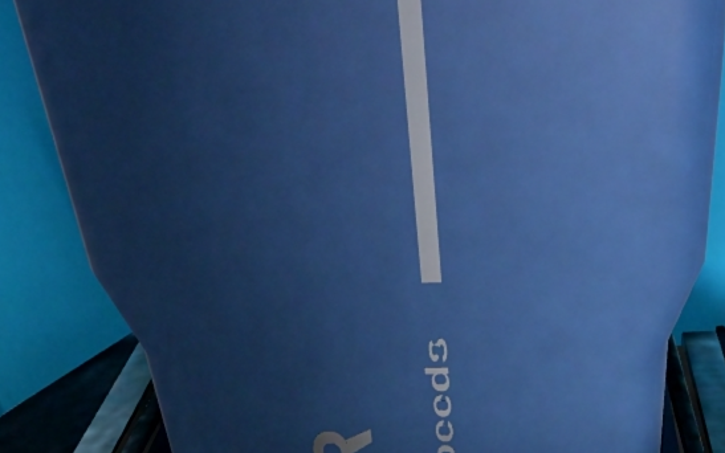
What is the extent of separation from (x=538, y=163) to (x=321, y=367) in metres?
0.020

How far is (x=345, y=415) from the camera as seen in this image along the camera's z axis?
0.220 feet

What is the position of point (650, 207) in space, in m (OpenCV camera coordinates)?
(0.017, -0.001, 0.057)

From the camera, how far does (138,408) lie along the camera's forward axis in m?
0.077

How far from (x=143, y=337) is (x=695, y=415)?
1.51 inches

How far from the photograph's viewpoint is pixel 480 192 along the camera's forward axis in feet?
0.191

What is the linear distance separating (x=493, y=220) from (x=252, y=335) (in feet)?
0.057

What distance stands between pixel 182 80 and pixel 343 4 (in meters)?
0.010

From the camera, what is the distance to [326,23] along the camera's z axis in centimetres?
5.5

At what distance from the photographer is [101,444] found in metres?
0.073

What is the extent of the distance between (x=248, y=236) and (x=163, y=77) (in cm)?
1.0

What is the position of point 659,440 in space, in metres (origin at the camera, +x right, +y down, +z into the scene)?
(0.020, 0.015, 0.067)

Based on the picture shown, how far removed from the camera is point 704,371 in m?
0.074

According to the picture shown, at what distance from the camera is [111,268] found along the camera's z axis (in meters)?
0.065

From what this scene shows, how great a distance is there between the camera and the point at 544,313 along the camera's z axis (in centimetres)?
6.1

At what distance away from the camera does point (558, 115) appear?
0.056 metres

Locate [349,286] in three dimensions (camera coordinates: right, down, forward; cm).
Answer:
(-0.1, 0.4, 6.3)
